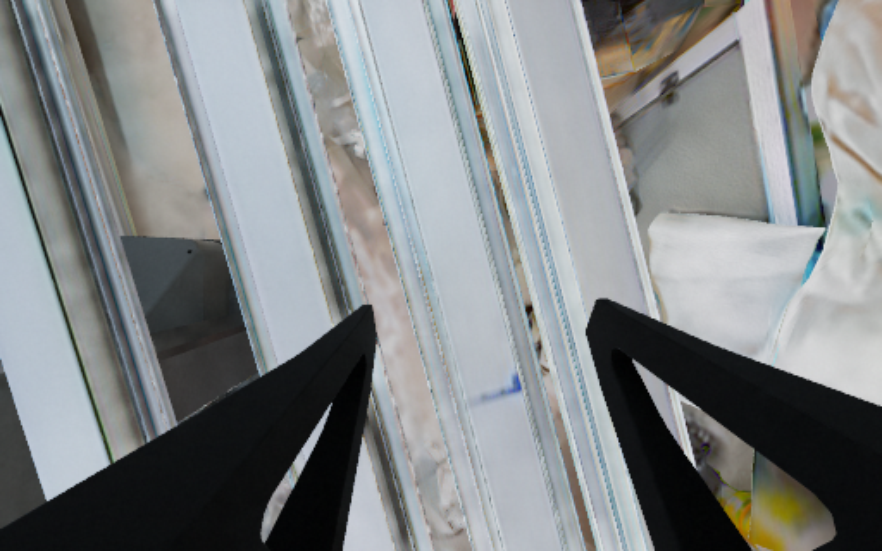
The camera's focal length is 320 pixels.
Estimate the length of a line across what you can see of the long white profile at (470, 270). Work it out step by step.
Actual size ~ 8.5 cm
Edge pixels: (403, 288), (513, 260)
Apparent size = sqrt((513 - 403)**2 + (288 - 260)**2) = 114 px
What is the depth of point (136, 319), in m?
0.217
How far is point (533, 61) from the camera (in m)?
0.197
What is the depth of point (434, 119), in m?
0.213
